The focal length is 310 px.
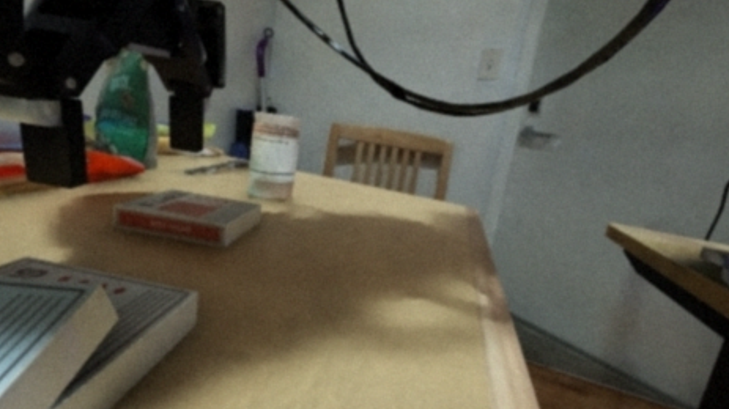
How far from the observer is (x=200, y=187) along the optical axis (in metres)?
0.385

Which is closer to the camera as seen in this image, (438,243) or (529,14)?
(438,243)

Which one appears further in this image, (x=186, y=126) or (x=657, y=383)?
(x=657, y=383)

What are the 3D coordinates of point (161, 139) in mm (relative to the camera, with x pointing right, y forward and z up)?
(-359, 532, 120)

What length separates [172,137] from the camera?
212 mm

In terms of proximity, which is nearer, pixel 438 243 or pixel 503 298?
pixel 503 298

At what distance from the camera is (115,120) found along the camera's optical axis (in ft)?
1.291

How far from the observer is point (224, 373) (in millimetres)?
132

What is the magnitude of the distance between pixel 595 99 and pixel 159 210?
1.662 meters

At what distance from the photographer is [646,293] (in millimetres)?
1285

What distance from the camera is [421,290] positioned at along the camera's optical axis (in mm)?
224

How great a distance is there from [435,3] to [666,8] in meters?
0.916

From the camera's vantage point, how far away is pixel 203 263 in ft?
0.695

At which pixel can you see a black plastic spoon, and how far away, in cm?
[238, 165], 52.0 cm

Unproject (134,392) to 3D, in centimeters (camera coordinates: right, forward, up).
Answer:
(-8.3, 11.8, -6.7)

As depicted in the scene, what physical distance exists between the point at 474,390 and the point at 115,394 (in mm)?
139

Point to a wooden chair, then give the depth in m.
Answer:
[388,136], 1.170 m

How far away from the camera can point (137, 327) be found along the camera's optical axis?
122 mm

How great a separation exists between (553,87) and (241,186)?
379 millimetres
